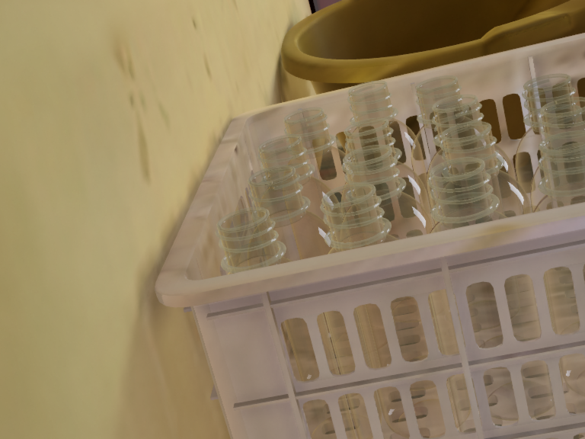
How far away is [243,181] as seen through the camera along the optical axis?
2.209ft

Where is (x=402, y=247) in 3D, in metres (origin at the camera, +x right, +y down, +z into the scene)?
(0.049, 0.012, 0.448)

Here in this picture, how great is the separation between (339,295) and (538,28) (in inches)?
18.69

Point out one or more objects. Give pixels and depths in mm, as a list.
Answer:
- white plastic crate [254,370]: 487 mm

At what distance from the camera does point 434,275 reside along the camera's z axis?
0.458 metres

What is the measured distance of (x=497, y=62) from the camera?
0.717m

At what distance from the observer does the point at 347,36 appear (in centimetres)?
117.5

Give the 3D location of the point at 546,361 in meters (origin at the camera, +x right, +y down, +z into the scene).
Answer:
(0.120, 0.067, 0.474)

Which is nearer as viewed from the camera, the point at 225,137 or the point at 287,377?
the point at 287,377

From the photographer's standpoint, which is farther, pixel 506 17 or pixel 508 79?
pixel 506 17

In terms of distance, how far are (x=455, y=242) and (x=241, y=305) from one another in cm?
10.6

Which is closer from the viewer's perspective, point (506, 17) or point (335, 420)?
point (335, 420)

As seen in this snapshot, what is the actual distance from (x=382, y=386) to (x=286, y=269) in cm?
7.9

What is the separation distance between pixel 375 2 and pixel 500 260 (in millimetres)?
786

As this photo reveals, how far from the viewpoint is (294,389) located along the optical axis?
0.487m

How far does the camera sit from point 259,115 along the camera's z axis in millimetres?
742

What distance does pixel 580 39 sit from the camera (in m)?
0.707

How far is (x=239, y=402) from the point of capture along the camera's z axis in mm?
494
